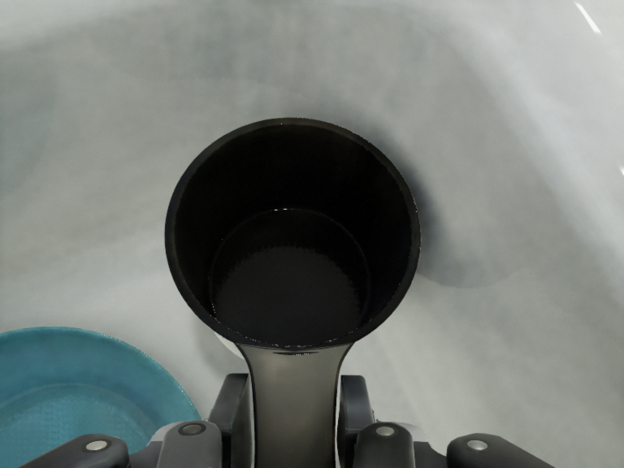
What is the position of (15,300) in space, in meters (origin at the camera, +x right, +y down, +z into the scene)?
(-0.145, 0.032, 0.277)

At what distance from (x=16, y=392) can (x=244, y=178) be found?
0.160 meters

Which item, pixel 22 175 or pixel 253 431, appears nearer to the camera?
pixel 22 175

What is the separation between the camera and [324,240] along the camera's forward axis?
0.764 ft

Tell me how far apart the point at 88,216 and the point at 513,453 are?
0.670 feet

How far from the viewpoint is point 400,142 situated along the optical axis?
0.183 metres

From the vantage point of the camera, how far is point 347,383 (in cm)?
15.6

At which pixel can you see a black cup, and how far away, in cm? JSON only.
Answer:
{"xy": [283, 216], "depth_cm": 23.6}

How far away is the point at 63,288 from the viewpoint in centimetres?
28.4

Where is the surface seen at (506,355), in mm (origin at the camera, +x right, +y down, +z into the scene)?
(59, 37, 173)

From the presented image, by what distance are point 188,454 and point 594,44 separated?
0.123 metres

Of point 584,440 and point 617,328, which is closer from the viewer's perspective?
point 617,328

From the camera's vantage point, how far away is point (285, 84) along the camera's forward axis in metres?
0.202

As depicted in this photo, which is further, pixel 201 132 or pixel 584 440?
pixel 201 132

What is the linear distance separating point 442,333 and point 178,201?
0.106 meters

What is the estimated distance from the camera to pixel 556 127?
0.125 m

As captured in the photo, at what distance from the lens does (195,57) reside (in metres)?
0.187

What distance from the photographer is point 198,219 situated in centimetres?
19.7
